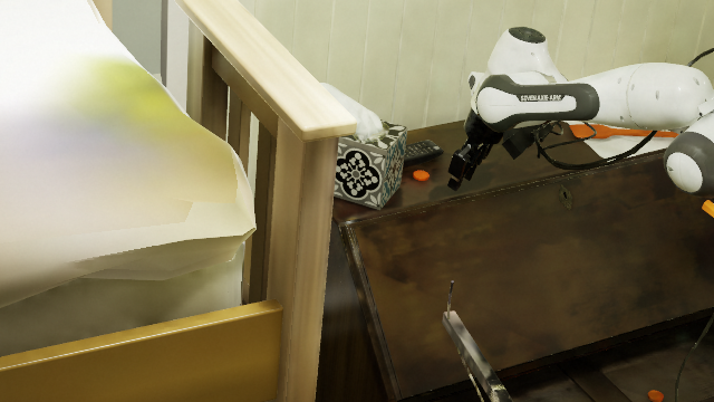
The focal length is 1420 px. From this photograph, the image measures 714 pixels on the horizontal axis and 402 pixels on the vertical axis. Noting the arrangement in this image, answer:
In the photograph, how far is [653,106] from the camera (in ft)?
7.36

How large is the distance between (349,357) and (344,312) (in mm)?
91

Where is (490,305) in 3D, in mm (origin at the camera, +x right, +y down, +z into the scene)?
(257, 201, 2738)

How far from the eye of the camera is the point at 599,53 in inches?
126.12

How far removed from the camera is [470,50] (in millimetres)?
3003

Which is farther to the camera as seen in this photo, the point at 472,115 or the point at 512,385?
the point at 512,385

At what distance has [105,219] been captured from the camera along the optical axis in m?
1.45

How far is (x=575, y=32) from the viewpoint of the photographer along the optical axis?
313.3 cm

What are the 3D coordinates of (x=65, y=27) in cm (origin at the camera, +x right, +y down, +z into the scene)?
(-37.4, -22.2, 182.0)

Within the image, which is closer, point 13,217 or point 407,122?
point 13,217

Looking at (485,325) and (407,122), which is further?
(407,122)

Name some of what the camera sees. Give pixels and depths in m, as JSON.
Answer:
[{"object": "black remote control", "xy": [416, 150], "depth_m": 2.876}]

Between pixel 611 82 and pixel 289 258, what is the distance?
3.084 feet

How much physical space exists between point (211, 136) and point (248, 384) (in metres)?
0.28

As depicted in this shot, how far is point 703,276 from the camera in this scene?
2.97m

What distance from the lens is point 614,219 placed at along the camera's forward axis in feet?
9.55

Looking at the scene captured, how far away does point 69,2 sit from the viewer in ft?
6.21

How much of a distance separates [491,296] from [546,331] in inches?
5.27
